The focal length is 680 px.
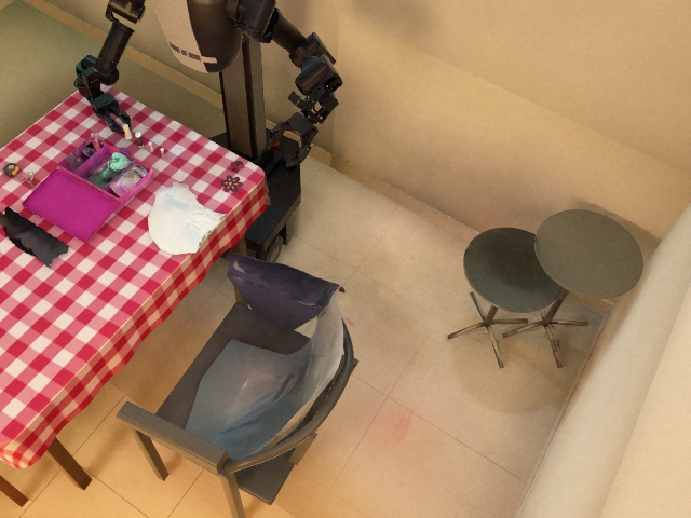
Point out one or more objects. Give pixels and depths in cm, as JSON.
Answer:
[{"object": "black fabric", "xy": [32, 242], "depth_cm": 219.6}, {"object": "blue-grey cloth", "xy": [235, 405], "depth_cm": 225.5}, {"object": "purple sewing box", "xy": [71, 203], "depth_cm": 229.4}, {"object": "white cloth", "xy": [168, 222], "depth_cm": 225.0}, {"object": "navy garment", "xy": [293, 307], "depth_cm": 225.6}]

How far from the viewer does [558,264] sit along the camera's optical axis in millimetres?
2475

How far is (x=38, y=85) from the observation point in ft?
12.173

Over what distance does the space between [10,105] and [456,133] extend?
2.395 meters

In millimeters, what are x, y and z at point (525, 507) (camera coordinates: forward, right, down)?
(2405, 636, 880)

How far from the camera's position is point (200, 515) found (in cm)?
249.4

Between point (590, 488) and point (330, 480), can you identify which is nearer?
point (590, 488)

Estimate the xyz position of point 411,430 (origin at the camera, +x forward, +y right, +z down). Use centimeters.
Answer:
(272.2, 26.6, 68.5)

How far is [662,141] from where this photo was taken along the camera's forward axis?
230.9cm

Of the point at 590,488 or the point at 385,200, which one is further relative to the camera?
the point at 385,200

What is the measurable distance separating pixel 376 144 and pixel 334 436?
52.80 inches

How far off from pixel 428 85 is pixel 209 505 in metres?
1.827

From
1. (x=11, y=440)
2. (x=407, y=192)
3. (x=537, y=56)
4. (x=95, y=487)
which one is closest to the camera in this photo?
(x=11, y=440)

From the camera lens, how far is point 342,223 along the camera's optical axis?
3289mm

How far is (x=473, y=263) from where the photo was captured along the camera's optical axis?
258.5cm

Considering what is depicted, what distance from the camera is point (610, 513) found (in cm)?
131.9

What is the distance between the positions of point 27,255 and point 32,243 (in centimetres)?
4.2

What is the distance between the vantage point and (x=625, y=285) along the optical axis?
2.440 metres
